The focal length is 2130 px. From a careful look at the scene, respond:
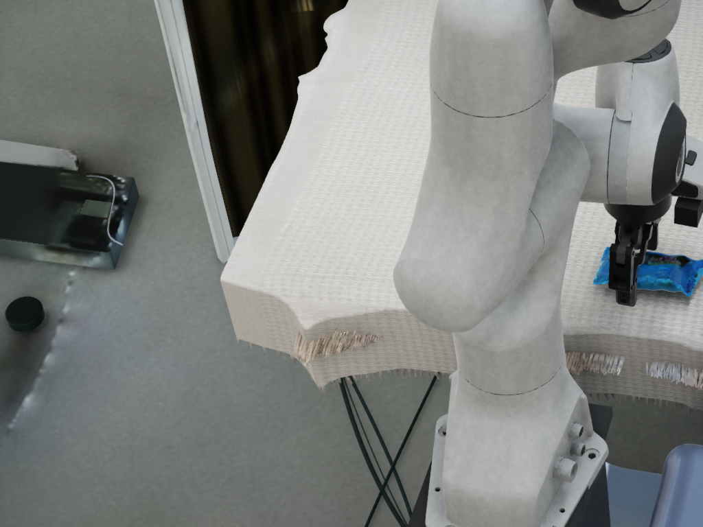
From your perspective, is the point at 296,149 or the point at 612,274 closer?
the point at 612,274

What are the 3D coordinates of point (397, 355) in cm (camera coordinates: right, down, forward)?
(5.4, 10.8, 250.1)

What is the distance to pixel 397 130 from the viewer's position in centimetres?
264.3

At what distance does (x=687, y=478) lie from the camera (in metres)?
2.175

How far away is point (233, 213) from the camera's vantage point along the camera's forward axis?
137.98 inches

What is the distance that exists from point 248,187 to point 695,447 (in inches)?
55.43

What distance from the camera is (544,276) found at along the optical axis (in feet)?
6.787

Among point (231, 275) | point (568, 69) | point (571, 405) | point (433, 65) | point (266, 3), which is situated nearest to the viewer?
point (433, 65)

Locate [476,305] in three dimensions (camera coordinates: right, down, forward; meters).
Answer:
(0.114, 0.039, 1.948)

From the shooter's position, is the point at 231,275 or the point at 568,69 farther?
the point at 231,275

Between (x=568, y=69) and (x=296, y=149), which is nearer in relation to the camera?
(x=568, y=69)

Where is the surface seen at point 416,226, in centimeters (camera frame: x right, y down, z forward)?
(6.0, -3.5, 196.4)

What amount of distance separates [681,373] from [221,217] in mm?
1265

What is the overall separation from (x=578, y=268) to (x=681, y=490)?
0.364 m

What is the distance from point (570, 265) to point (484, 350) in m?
0.384

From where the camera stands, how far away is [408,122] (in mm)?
2651

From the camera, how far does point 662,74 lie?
7.035 feet

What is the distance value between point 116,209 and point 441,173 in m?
1.751

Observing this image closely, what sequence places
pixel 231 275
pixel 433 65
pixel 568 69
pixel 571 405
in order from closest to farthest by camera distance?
pixel 433 65, pixel 568 69, pixel 571 405, pixel 231 275

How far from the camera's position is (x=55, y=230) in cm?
359.6

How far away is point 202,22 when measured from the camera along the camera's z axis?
10.609ft

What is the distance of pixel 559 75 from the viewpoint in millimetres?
2031

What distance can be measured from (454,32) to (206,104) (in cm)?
156.8
